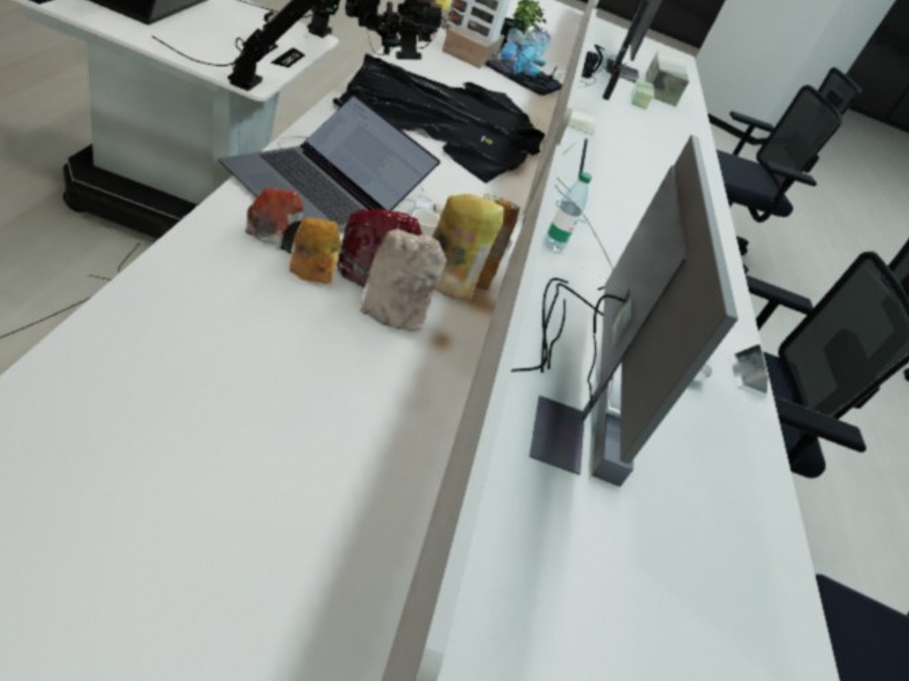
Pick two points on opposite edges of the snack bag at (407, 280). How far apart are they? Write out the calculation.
True span ≈ 13.6 cm
Edges: (371, 268), (435, 290)
Apparent span = √((435 - 371)² + (290 - 268)²) = 68 px
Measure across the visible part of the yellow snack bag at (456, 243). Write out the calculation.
True span ≈ 12.6 cm
Edges: (433, 234), (486, 256)
Apparent span = √((486 - 433)² + (256 - 234)²) = 57 px
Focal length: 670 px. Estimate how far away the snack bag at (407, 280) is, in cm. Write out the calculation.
Depth = focal length × true span / apparent span = 670 × 13.6 / 68 = 134.0 cm
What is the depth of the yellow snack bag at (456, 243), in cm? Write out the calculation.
Depth = focal length × true span / apparent span = 670 × 12.6 / 57 = 148.1 cm
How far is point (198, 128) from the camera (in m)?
2.279
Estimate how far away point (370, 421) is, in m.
1.183
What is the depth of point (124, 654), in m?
0.802
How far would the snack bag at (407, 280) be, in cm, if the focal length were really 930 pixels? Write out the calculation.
Depth = focal length × true span / apparent span = 930 × 13.6 / 68 = 186.0 cm
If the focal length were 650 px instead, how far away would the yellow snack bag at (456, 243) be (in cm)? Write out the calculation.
Depth = focal length × true span / apparent span = 650 × 12.6 / 57 = 143.7 cm
